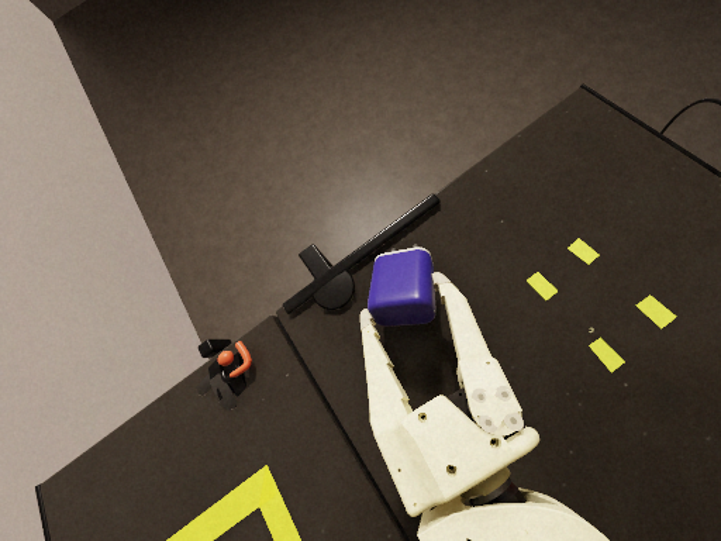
Operator: How much distance separates the camera from the point at (699, 23) (metres)? No need to be exact.
Robot: Approximately 1.06 metres.
Operator: is the point at (509, 72) behind the point at (100, 488) depth-wise
(yes/no)
Robot: Yes.
Operator: which is deeper the point at (231, 193) or the point at (569, 214)
Robot: The point at (231, 193).
Operator: How far off is the point at (523, 62) from whoever took this picture (metres)? No need to be exact.
Robot: Approximately 1.14 metres.
Operator: Estimate the distance from the camera to the point at (540, 92). Use metres. No need to be exact.
Robot: Approximately 1.09 metres.
